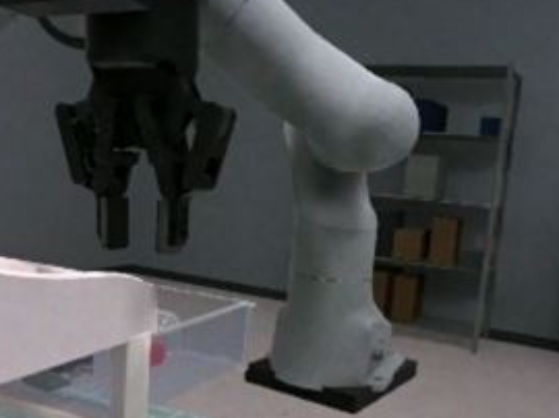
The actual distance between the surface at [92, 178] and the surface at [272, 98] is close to 0.32 meters.
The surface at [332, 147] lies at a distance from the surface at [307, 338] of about 0.24 meters.
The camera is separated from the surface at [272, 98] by 0.72 meters.
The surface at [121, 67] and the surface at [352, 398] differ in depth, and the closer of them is the surface at [121, 67].
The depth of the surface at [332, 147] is 0.71 meters.
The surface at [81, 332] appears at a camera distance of 0.29 meters.
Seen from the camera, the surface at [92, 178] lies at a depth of 0.45 meters.
